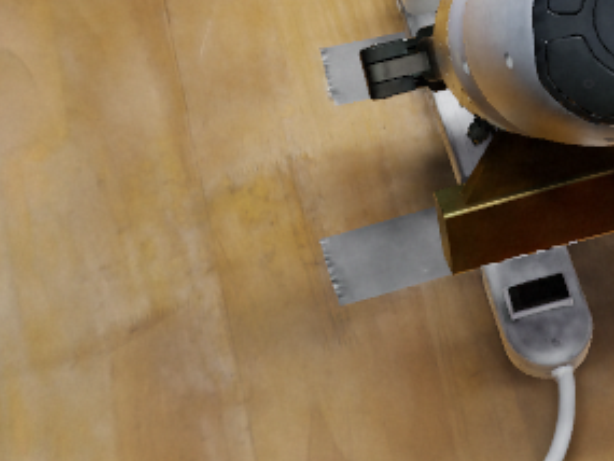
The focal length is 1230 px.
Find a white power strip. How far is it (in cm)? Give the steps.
Position in the image: (535, 330)
Edge pixels: (499, 331), (585, 303)
Apparent span = sqrt((585 - 499)^2 + (331 - 303)^2) = 90 px
Physical span ≈ 5.1 cm
Depth = focal length * physical span / apparent span = 1230 * 5.1 / 90 = 69.7 cm
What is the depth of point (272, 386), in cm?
71.6
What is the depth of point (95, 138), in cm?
80.4
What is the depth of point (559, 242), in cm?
57.7
